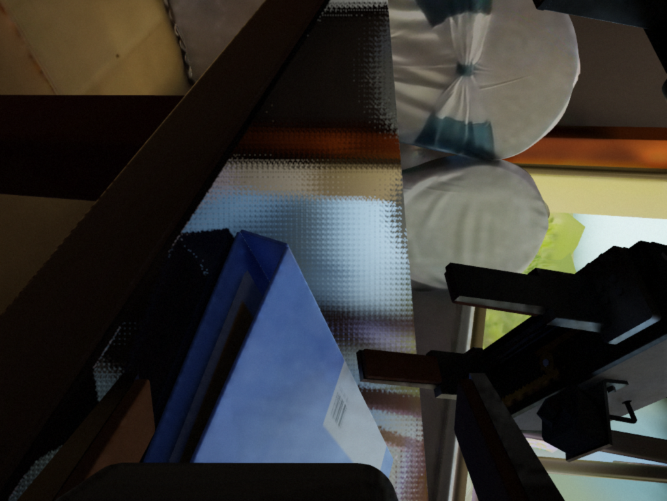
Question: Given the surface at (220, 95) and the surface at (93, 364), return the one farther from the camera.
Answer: surface at (220, 95)

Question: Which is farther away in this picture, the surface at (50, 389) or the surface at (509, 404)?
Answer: surface at (509, 404)

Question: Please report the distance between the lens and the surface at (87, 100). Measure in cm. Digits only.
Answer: 39.7

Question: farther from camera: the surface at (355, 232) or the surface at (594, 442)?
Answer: surface at (355, 232)

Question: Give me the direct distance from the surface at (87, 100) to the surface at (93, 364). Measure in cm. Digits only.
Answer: 33.5

